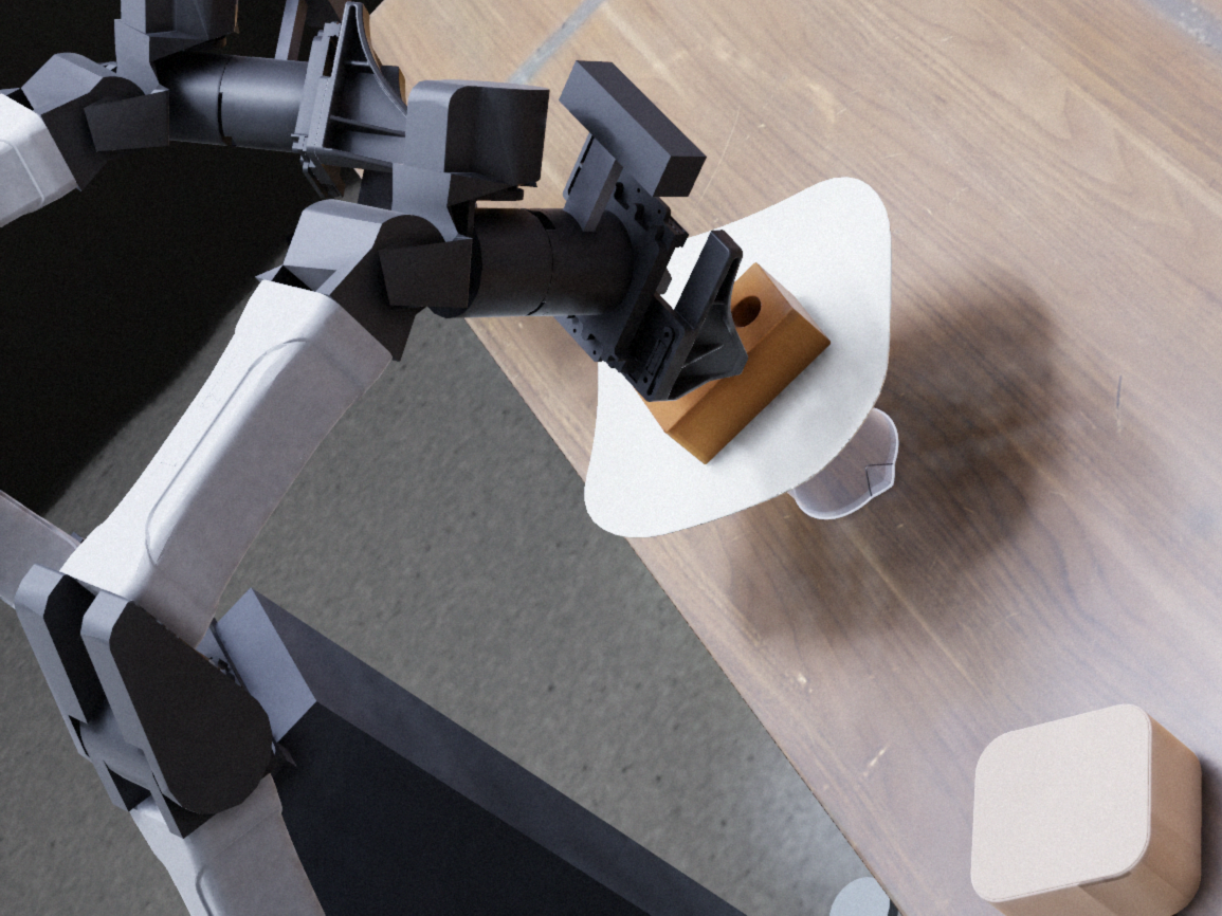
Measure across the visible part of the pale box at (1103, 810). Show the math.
True size ≈ 11.5 cm
Opposite edges: (973, 810), (1200, 810)
Size in pixels = 1200 − 973 = 227 px
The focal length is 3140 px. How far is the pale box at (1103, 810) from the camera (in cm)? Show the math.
Depth = focal length × true size / size in pixels = 3140 × 11.5 / 227 = 159.1 cm
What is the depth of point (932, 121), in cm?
197.4
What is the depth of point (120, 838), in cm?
357.2
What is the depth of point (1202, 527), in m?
1.674
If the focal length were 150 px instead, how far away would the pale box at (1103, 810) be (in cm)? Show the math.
Depth = focal length × true size / size in pixels = 150 × 11.5 / 227 = 7.6 cm
